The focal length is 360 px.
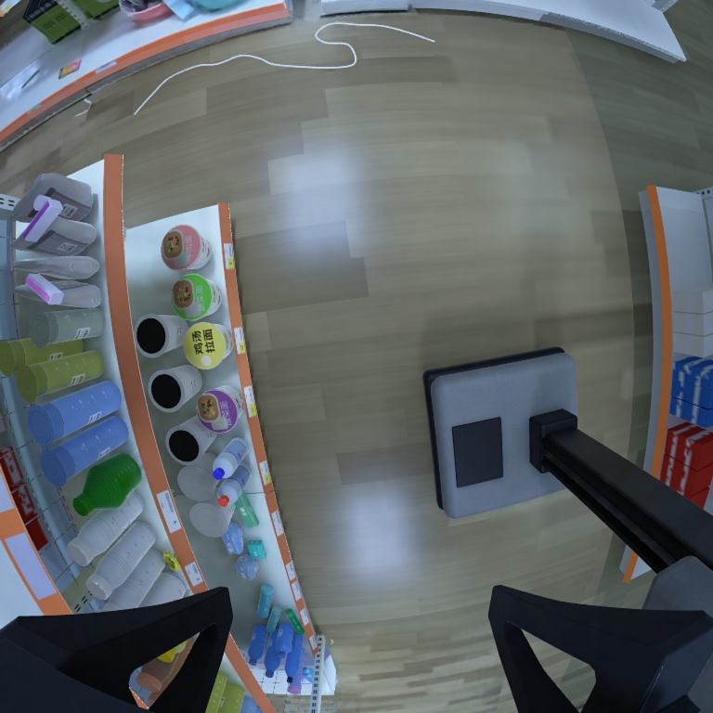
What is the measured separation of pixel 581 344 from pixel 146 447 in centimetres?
134.6

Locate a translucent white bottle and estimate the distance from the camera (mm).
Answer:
(124,561), 488 mm

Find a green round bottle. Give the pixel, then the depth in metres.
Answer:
(122, 481), 0.511 metres

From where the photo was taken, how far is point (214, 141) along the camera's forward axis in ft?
3.388

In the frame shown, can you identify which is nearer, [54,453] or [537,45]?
[54,453]

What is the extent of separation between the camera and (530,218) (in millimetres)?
1079

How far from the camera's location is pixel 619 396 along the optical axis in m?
1.175

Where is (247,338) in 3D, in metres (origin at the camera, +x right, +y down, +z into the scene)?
(-0.352, -0.058, 1.135)

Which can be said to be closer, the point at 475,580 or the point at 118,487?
the point at 118,487

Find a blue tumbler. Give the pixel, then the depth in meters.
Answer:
(58,470), 0.388 meters

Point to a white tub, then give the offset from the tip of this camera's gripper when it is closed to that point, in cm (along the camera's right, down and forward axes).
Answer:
(187, 444), offset (-46.7, 15.8, 81.1)

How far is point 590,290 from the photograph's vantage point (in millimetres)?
1114

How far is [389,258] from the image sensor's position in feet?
3.611

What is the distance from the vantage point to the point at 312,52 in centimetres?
98.1

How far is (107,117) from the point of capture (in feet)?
3.268

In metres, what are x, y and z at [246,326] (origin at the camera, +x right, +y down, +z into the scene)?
(-0.353, -0.097, 1.129)

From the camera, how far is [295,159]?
104.9 cm

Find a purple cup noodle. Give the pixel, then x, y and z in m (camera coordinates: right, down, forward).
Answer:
(220,408), at (-0.372, 0.141, 0.941)

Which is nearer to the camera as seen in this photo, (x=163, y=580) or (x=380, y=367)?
(x=163, y=580)

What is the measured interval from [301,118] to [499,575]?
76.22 inches

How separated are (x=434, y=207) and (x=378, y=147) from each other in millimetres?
273

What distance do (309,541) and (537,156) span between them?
164.5 cm
